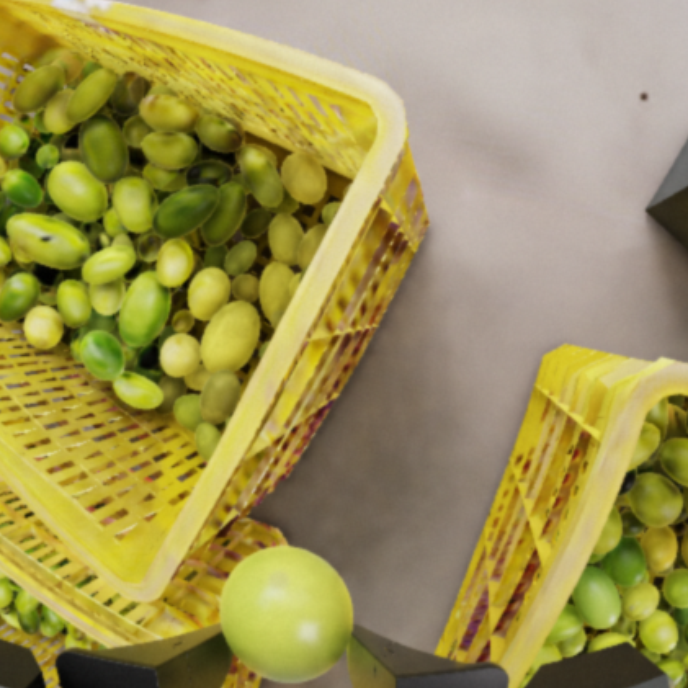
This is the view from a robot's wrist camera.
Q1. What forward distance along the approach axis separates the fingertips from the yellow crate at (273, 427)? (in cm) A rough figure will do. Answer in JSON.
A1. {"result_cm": 14}

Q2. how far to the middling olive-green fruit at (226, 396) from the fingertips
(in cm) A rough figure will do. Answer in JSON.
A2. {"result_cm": 31}

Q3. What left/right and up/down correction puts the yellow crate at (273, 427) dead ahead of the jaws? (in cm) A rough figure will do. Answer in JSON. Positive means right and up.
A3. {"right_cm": -2, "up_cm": 6}

